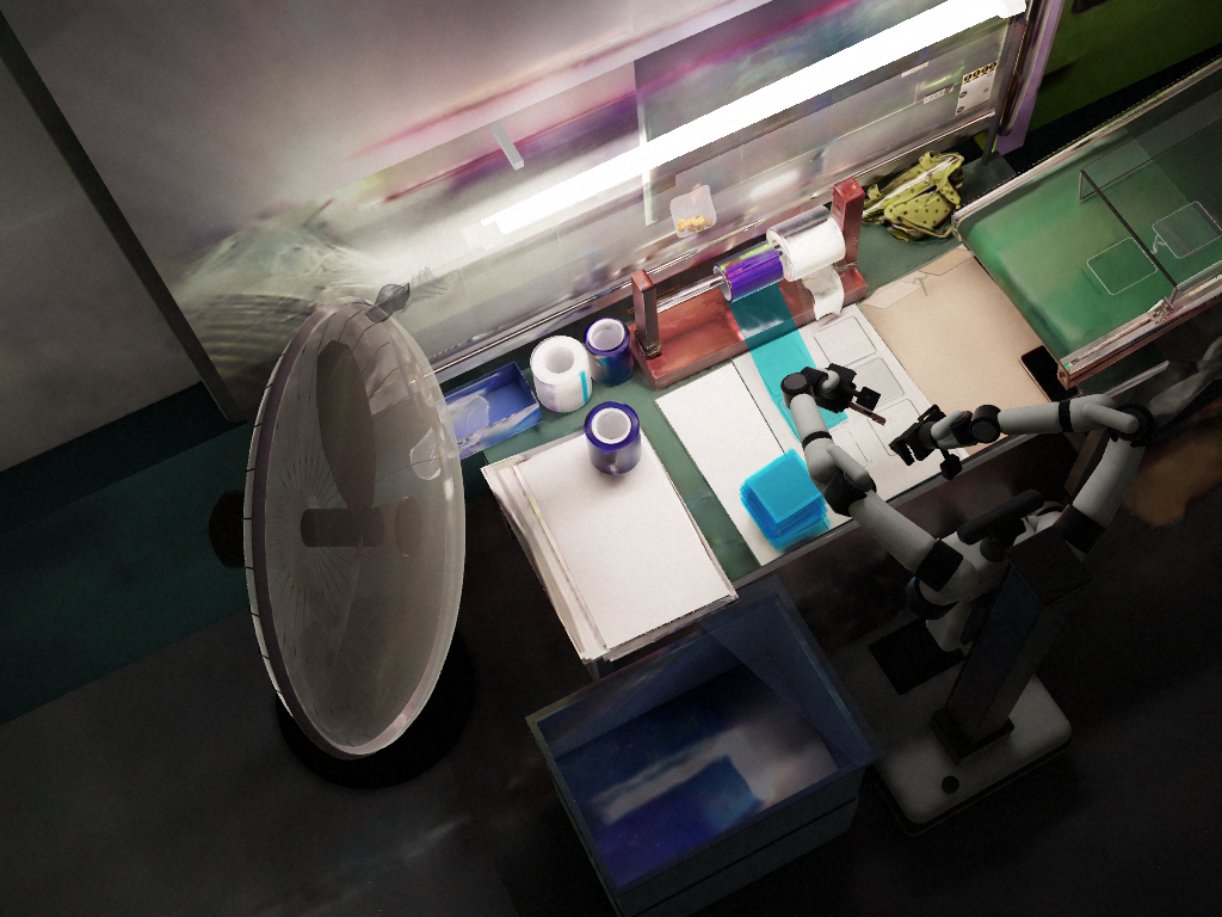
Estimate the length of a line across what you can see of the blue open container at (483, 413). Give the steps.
Real size ≈ 15.7 cm
Edges: (474, 379), (503, 440)
Size in the image = sqrt((503 - 474)^2 + (440 - 379)^2) = 68 px
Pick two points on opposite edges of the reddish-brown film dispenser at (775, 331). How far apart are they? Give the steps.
Real size ≈ 57.4 cm
Edges: (654, 386), (866, 292)
Size in the image = sqrt((866 - 654)^2 + (386 - 292)^2) = 232 px
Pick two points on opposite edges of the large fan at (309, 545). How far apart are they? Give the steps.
Real size ≈ 52.4 cm
Edges: (213, 551), (465, 536)
Size in the image = sqrt((465 - 213)^2 + (551 - 536)^2) = 252 px
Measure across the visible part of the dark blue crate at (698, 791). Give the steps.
Real size ≈ 51.2 cm
Edges: (651, 653), (756, 849)
Size in the image = sqrt((756 - 651)^2 + (849 - 653)^2) = 222 px
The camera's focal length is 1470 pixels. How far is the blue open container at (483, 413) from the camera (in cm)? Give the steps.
Distance = focal length * real size / size in the image = 1470 * 15.7 / 68 = 339.4 cm
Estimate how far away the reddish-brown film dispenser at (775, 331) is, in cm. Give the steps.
Distance = focal length * real size / size in the image = 1470 * 57.4 / 232 = 363.7 cm
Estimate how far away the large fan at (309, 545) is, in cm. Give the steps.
Distance = focal length * real size / size in the image = 1470 * 52.4 / 252 = 305.7 cm
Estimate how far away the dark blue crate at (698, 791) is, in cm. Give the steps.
Distance = focal length * real size / size in the image = 1470 * 51.2 / 222 = 339.0 cm
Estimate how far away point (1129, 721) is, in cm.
380.9
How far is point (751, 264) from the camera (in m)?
3.361
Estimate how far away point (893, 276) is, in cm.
359.9
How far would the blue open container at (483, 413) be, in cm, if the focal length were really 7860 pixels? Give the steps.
Distance = focal length * real size / size in the image = 7860 * 15.7 / 68 = 1814.7 cm
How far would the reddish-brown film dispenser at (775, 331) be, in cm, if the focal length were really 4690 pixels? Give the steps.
Distance = focal length * real size / size in the image = 4690 * 57.4 / 232 = 1160.4 cm
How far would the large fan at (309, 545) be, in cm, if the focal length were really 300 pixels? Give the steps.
Distance = focal length * real size / size in the image = 300 * 52.4 / 252 = 62.4 cm
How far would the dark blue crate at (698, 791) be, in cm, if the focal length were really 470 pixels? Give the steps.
Distance = focal length * real size / size in the image = 470 * 51.2 / 222 = 108.4 cm
